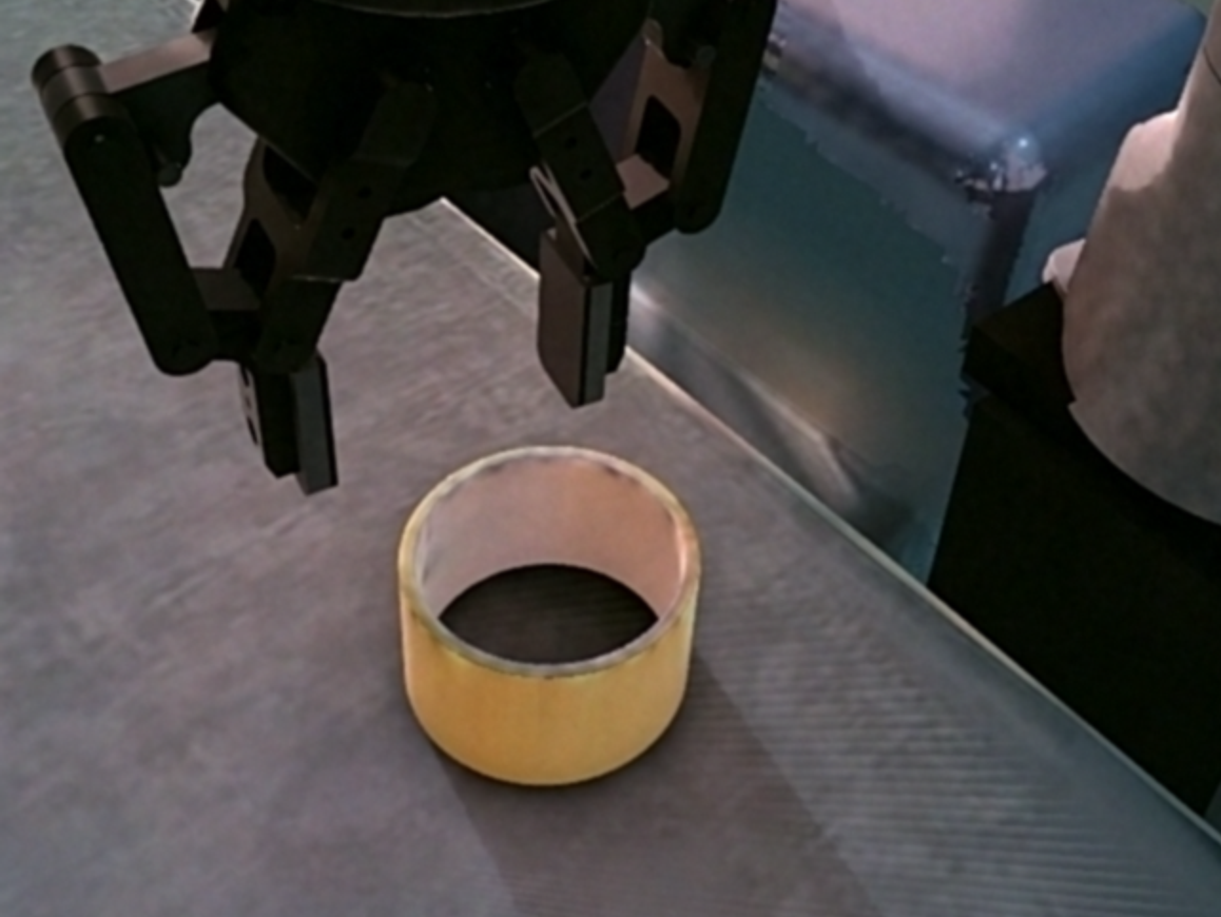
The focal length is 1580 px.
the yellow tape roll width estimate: 8 cm.
